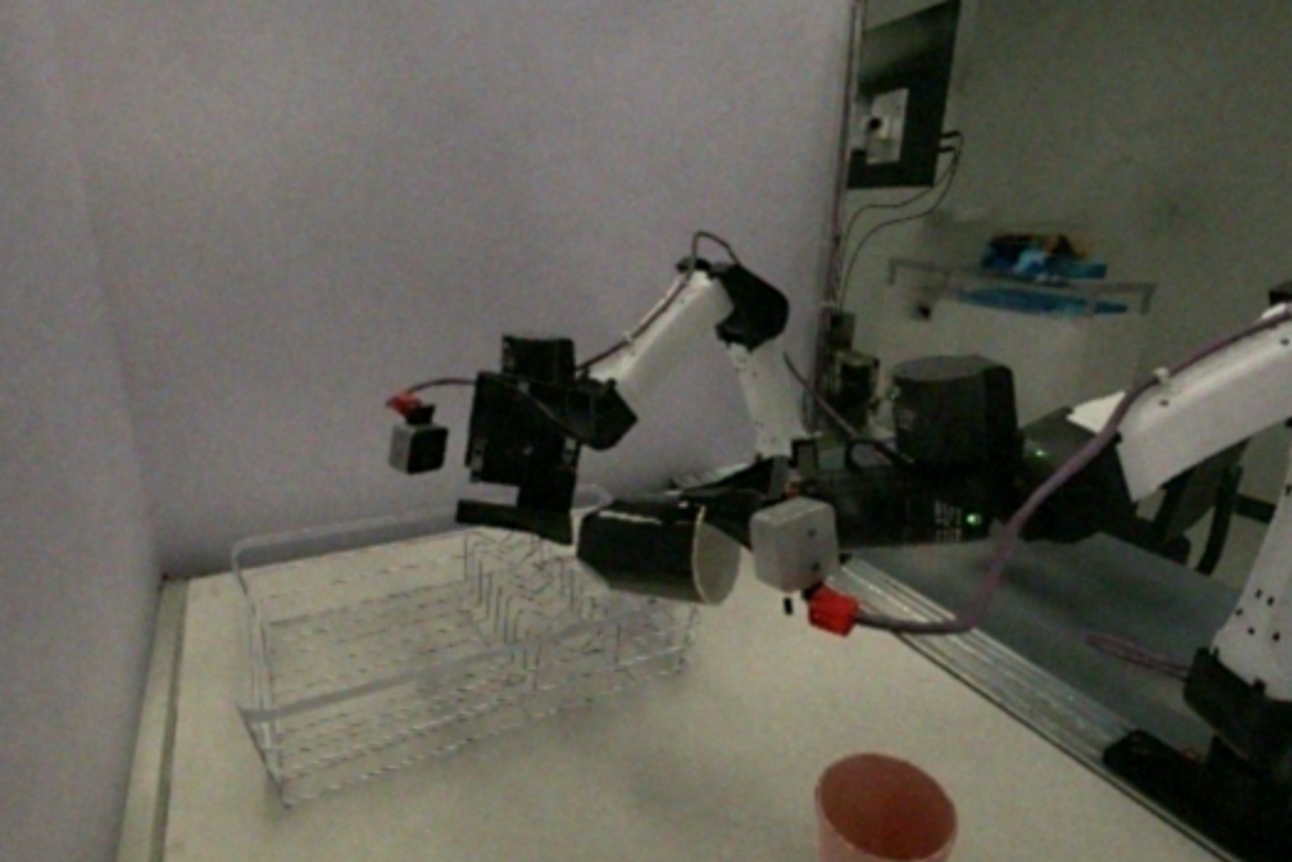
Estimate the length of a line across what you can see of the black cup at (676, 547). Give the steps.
Actual span ≈ 13.0 cm
Endpoints: (578, 531), (740, 558)
Span in the image = √((740 − 578)² + (558 − 531)²) = 164 px
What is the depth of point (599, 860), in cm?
53.9
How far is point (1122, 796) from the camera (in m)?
0.634
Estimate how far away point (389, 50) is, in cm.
87.8
